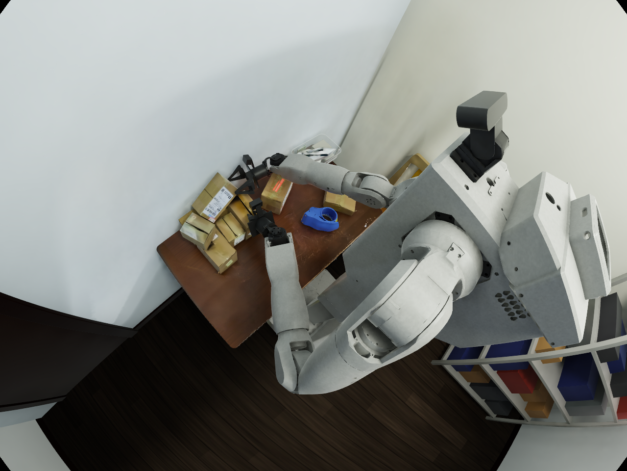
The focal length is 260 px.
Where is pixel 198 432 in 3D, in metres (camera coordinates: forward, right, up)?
(1.295, -0.766, -1.309)

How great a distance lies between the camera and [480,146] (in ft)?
1.080

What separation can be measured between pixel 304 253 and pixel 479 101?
3.150ft

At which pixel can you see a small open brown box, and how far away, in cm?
(195, 232), 92.3 cm

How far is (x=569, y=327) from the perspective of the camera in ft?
0.784

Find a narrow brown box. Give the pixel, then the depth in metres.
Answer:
(236,234), 1.024 metres

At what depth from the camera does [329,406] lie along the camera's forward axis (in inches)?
62.11

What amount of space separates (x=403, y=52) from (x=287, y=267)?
1.166 m

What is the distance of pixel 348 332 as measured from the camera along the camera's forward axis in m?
0.414

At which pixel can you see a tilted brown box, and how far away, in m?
[218, 199], 0.973 m

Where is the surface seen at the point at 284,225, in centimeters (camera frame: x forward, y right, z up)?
(119.8, -13.0, 4.3)

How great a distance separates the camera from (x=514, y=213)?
13.42 inches

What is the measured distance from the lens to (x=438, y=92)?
3.512 feet

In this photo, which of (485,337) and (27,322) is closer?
(485,337)

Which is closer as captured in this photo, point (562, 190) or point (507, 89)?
point (562, 190)

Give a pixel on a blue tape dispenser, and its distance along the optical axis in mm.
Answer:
[313,219], 1169 mm

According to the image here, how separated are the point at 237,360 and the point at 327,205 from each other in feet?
3.834

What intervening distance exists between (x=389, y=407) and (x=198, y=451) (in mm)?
1418

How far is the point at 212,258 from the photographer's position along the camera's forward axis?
3.174ft

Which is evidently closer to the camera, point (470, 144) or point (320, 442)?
point (470, 144)

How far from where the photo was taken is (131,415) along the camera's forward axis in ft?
3.953
